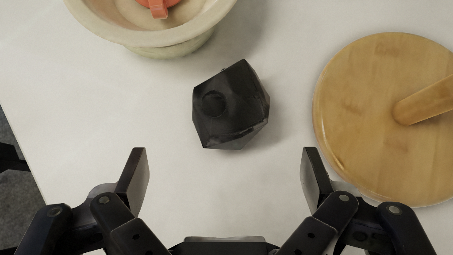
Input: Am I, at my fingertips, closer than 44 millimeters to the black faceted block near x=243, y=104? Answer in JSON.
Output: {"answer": false}
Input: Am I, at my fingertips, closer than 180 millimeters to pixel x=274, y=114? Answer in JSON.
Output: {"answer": true}
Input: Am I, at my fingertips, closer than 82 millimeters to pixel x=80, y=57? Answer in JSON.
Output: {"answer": false}
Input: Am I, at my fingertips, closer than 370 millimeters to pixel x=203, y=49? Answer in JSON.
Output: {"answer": true}
